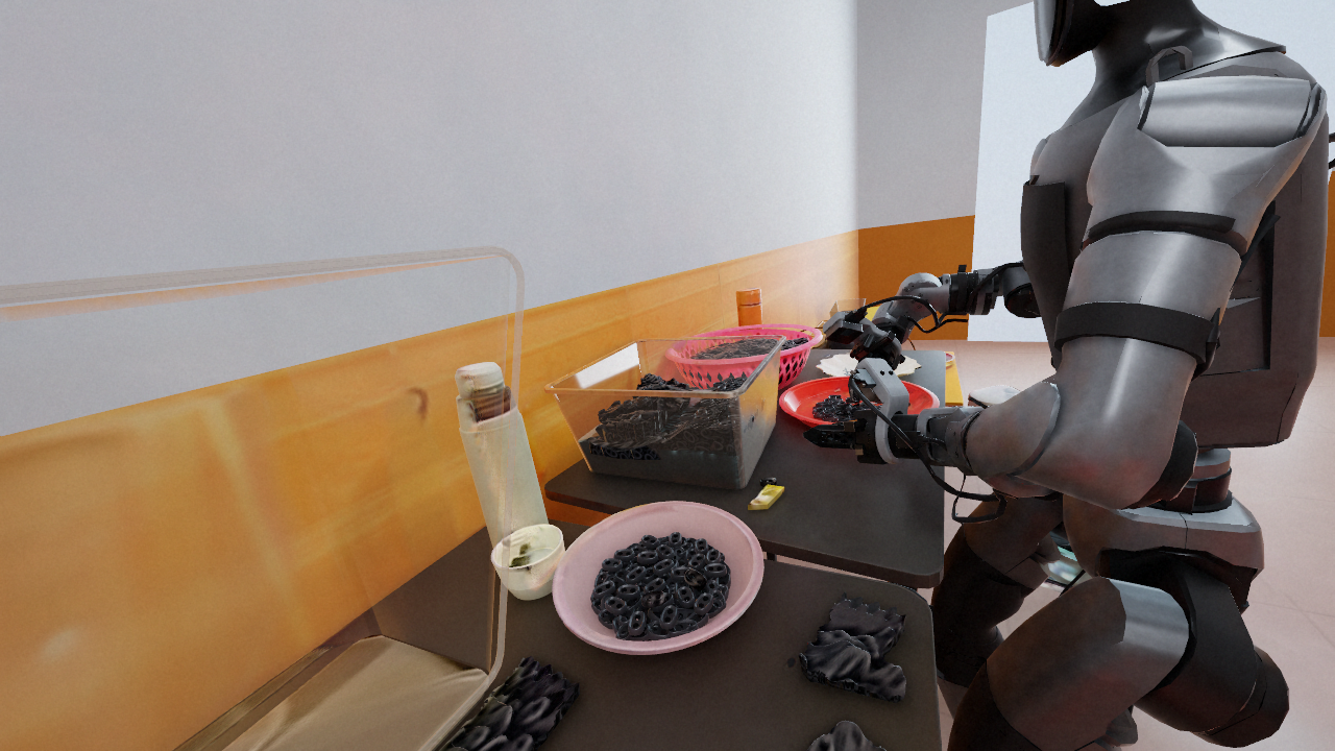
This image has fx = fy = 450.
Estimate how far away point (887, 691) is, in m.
0.300
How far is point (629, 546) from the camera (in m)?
0.476
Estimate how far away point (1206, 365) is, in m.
0.231
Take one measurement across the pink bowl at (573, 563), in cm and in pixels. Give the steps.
Actual span: about 18.7 cm
Edge pixels: (554, 603), (762, 552)
Apparent span = sqrt((762 - 554)^2 + (603 - 552)^2) = 214 px
